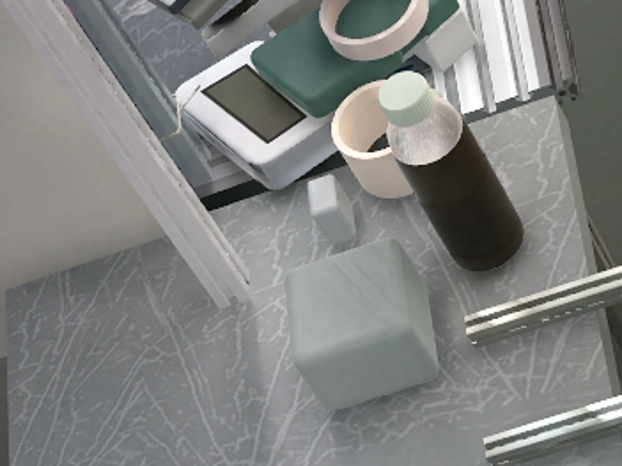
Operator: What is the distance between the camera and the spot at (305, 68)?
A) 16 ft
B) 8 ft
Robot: B)
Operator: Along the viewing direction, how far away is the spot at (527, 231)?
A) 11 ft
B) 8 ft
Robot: B)
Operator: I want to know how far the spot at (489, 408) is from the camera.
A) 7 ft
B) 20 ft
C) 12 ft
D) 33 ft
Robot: A)
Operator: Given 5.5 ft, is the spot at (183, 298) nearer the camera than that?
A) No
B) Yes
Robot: A)
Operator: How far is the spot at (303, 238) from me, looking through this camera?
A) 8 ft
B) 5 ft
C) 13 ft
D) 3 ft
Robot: A)
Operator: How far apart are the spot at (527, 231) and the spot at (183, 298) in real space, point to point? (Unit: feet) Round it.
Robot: 1 ft
